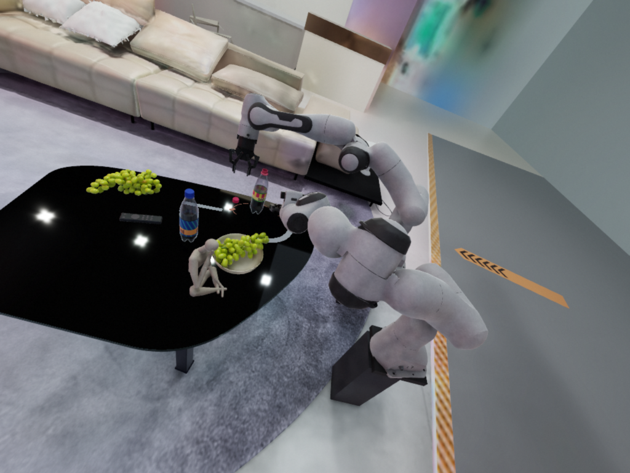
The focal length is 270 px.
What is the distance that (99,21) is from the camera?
1979mm

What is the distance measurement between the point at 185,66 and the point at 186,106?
495 millimetres

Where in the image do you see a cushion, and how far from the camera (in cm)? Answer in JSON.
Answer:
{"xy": [187, 56], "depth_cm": 216.0}

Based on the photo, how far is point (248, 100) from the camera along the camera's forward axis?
3.599 feet

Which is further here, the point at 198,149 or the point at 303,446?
the point at 198,149

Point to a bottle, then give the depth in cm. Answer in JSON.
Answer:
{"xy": [185, 220], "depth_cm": 95.3}

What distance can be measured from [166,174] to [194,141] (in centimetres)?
53.4

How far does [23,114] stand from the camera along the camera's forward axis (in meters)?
1.785

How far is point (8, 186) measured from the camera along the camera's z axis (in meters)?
1.380

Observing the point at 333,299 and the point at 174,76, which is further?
the point at 174,76

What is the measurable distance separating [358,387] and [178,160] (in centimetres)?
191.0

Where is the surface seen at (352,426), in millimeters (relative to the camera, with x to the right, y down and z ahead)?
(157, 803, 1126)

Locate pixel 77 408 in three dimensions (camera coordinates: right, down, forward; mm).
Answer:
(-793, 573, 891)

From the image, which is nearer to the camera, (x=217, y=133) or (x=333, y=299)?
(x=333, y=299)

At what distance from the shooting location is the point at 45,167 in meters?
1.539

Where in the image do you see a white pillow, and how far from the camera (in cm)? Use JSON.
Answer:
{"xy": [98, 18], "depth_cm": 197.6}

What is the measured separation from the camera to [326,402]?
1.159 metres

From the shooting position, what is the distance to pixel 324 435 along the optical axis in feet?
3.511

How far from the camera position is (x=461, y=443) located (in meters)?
1.225

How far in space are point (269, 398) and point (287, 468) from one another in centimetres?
23.3

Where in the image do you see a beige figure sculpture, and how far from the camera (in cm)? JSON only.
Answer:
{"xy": [197, 256], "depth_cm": 80.1}
